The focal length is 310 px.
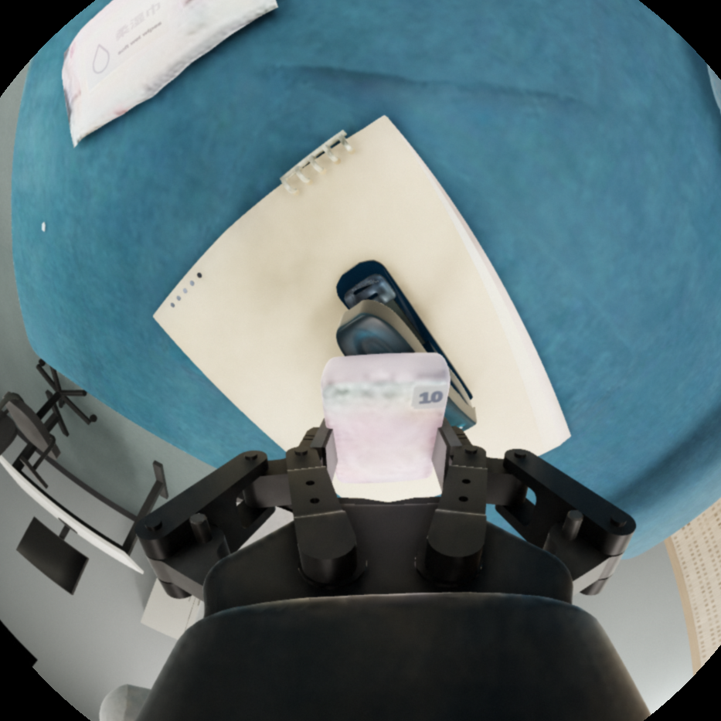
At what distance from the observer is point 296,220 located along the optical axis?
0.161 m

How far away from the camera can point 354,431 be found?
0.138m

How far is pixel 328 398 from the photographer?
0.418 feet

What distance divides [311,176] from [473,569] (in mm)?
178

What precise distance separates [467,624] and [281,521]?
37.8 centimetres

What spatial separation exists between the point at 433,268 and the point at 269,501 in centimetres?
14.5

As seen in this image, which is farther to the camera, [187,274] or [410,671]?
[187,274]

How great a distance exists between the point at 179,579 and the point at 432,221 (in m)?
0.184

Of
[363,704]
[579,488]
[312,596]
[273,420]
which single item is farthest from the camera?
[273,420]

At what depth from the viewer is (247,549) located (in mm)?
61

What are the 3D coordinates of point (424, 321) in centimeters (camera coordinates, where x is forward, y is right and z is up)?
(18.9, 4.0, 2.4)

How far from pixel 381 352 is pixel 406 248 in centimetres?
6.5

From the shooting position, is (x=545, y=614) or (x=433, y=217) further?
(x=433, y=217)

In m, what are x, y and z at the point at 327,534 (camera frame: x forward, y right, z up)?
(0.057, -0.007, -0.036)

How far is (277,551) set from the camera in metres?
0.061

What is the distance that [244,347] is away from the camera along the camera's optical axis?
8.50 inches

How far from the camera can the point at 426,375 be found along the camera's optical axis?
123 millimetres

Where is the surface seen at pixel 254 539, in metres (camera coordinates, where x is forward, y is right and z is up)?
(0.313, -0.126, -0.212)

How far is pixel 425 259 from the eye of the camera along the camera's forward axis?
0.167 meters

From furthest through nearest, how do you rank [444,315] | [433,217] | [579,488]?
[444,315], [433,217], [579,488]

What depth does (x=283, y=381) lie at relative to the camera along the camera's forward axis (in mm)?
230

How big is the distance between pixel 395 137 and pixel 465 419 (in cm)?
16.6

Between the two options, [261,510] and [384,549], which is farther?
[261,510]
